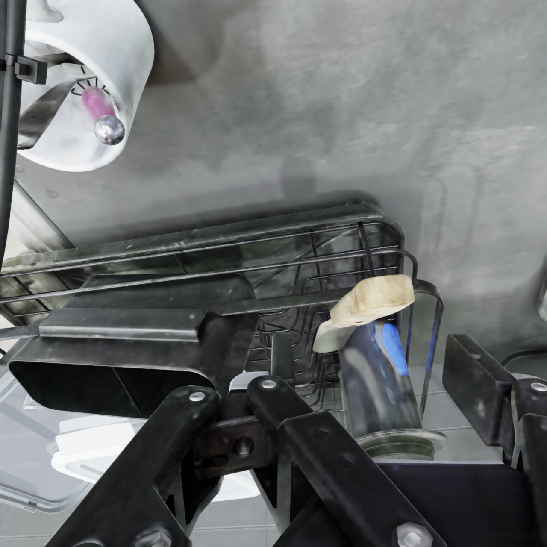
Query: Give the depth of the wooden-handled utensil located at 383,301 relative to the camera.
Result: 19.6 cm
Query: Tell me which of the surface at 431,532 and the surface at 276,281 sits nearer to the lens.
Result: the surface at 431,532
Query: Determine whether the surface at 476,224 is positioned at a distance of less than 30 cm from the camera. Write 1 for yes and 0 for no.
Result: 0
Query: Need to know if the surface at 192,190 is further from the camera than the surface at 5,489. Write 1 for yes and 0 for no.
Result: 0
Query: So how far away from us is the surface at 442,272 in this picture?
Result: 44.6 cm
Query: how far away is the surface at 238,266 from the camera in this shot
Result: 41.7 cm
